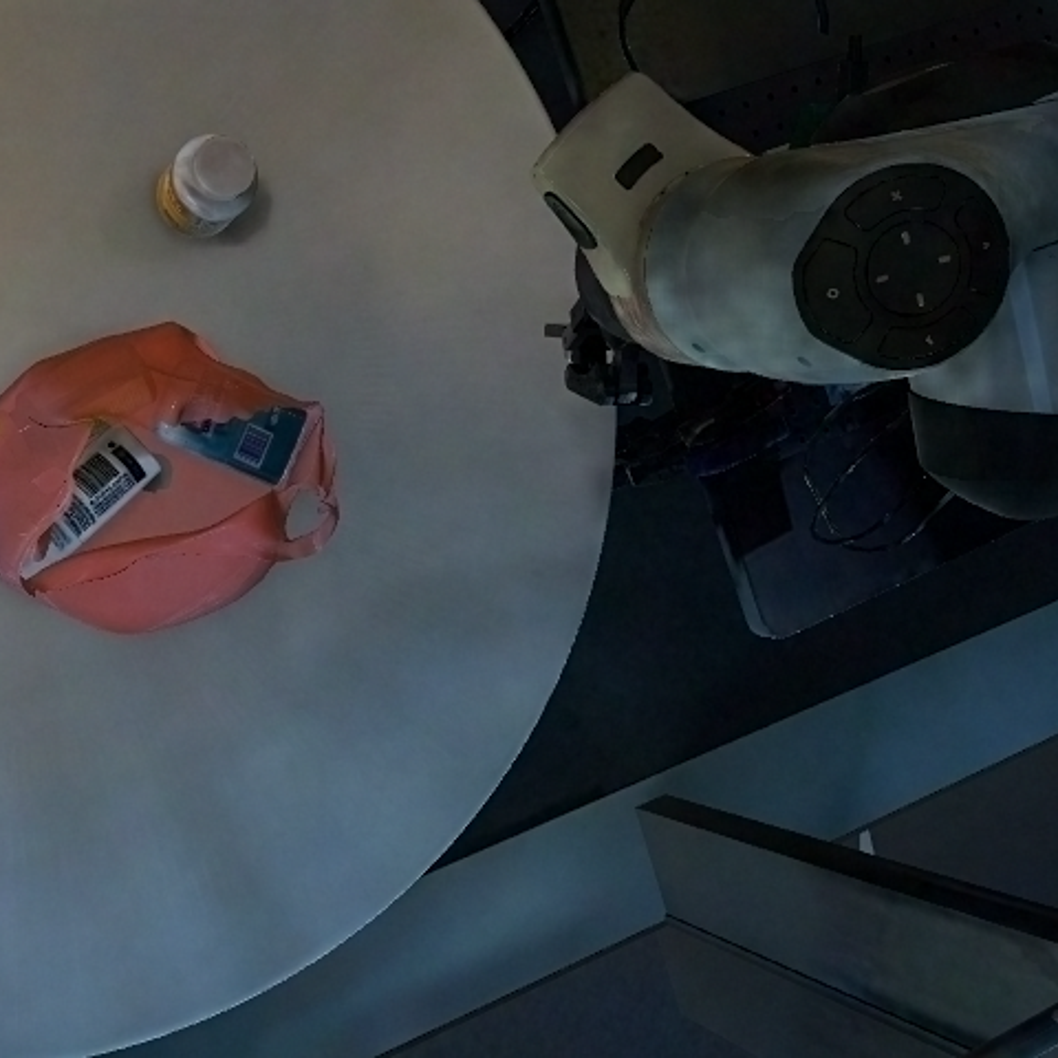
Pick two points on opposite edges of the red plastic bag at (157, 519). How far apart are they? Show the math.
Actual size ~ 19.9 cm
Endpoints: (97, 339), (191, 621)
Size in the image = sqrt((191 - 97)**2 + (621 - 339)**2) = 297 px
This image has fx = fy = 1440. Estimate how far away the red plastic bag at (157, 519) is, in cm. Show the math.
Depth = focal length * actual size / size in the image = 1440 * 19.9 / 297 = 96.5 cm
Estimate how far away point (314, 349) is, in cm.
103.3
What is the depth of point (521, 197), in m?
1.087
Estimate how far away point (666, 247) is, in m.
0.580
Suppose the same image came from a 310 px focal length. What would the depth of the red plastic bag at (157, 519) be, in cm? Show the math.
Depth = focal length * actual size / size in the image = 310 * 19.9 / 297 = 20.8 cm
